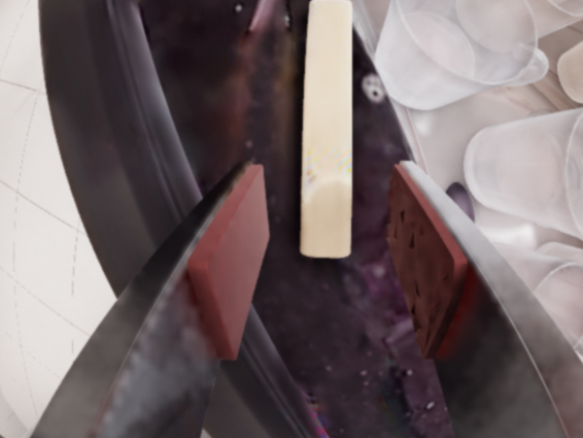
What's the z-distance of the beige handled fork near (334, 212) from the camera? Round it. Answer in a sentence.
The depth is 0.10 meters.

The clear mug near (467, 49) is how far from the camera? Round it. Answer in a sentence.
The clear mug near (467, 49) sits about 0.16 meters away.

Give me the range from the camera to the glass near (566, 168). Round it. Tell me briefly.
About 0.09 meters.

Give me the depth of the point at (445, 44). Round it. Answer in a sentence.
That's 0.16 meters.

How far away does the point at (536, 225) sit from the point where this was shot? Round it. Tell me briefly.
Depth: 0.21 meters.

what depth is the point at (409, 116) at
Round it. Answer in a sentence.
The point at (409, 116) sits about 0.21 meters away.

